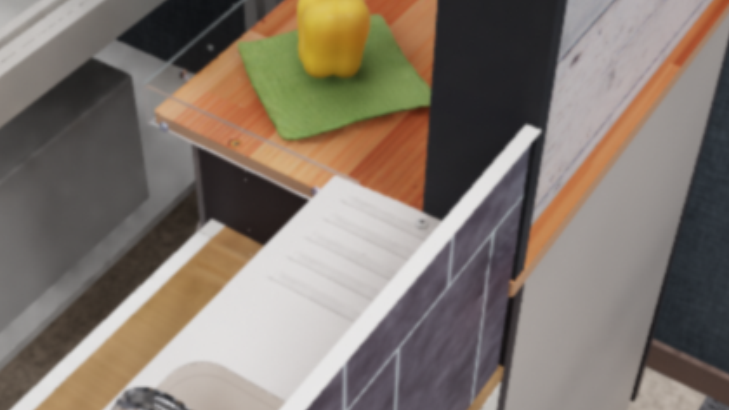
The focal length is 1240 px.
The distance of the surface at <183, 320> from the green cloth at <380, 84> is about 20.1cm.
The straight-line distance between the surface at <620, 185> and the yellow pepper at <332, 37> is 21.7cm.
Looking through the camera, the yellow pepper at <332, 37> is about 78.5cm away.
